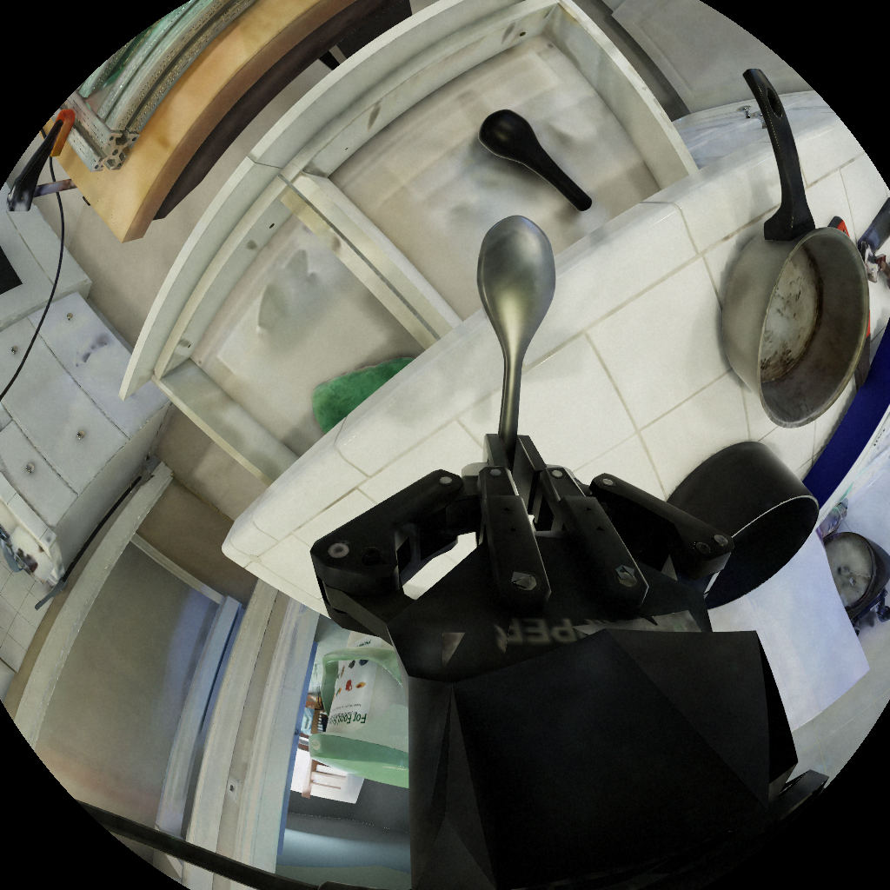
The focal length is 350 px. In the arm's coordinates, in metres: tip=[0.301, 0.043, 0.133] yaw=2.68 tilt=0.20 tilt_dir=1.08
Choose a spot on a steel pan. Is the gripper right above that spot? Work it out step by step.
Steel pan: at (774, 328)
Spot straight below the gripper: (489, 378)
Error right in the picture ≈ 0.249 m
Error up in the picture ≈ 0.077 m
Picture right, in the arm's axes = (cos(yaw), sin(yaw)) = (cos(2.68), sin(2.68)) = (-0.895, 0.445)
Picture up, in the arm's axes = (-sin(yaw), cos(yaw)) = (-0.445, -0.895)
Move = error right × picture right + error up × picture up = 0.249 × (-0.895, 0.445) + 0.077 × (-0.445, -0.895) = (-0.257, 0.042) m
New position = tip + move = (0.301, 0.043) + (-0.257, 0.042) = (0.044, 0.085) m
Distance to move = √((-0.257)² + 0.042²) = 0.260 m
Lined up (within 0.02 m)? 0.260 ≥ 0.02, so no
